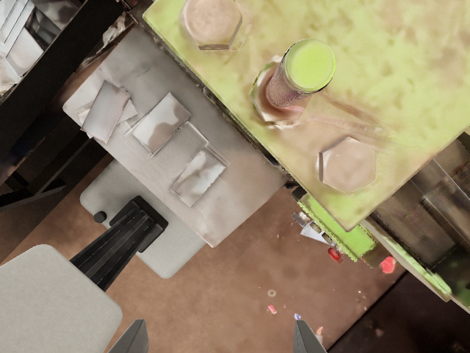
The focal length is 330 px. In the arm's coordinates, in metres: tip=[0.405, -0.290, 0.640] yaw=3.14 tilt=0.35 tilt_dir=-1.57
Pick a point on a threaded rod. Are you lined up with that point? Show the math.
Threaded rod: at (310, 67)
Where the gripper would land: (232, 161)
Error right in the picture: about 0.034 m
Error up in the picture: about 0.094 m
Picture right, in the arm's axes = (cos(yaw), sin(yaw)) = (cos(3.14), sin(3.14)) = (-1.000, 0.002)
Picture up, in the arm's axes = (-sin(yaw), cos(yaw)) = (-0.002, -1.000)
Move = error right * picture right + error up * picture up = 0.034 * (-1.000, 0.002) + 0.094 * (-0.002, -1.000) = (-0.034, -0.094) m
Goal = tip + move = (0.405, -0.290) + (-0.034, -0.094) = (0.371, -0.384) m
Distance to move = sqrt((-0.034)^2 + (-0.094)^2) = 0.100 m
Lined up (within 0.02 m)? 0.100 >= 0.02, so no
